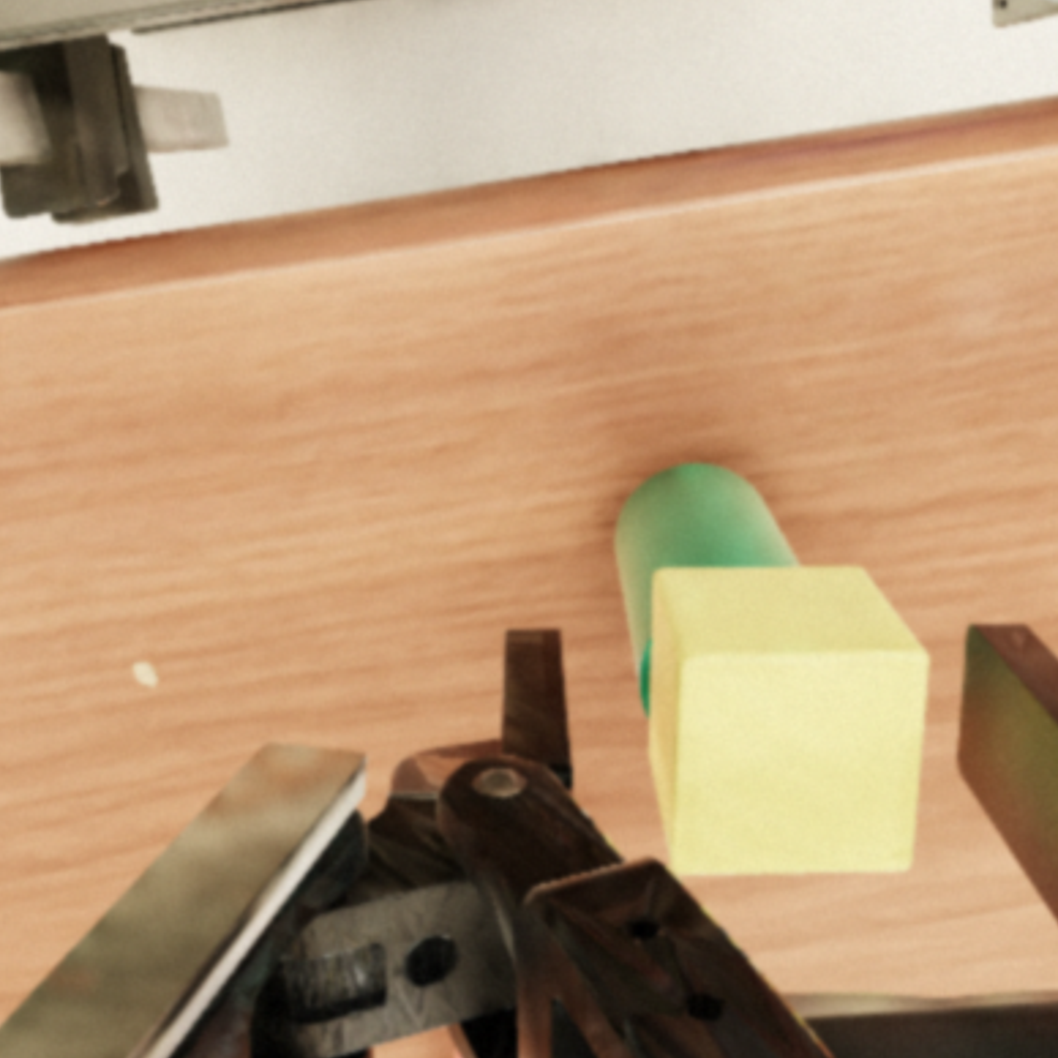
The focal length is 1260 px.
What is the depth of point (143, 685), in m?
0.24
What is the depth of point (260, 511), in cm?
23.4
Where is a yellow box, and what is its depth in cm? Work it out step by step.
Location: (792, 759)
Edges: (789, 567), (789, 872)
Apparent size = 872 - 567 = 305 px
True size: about 3.9 cm
Distance = focal length * true size / apparent size = 1260 * 3.9 / 305 = 16.1 cm
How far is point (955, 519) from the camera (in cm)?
23.7
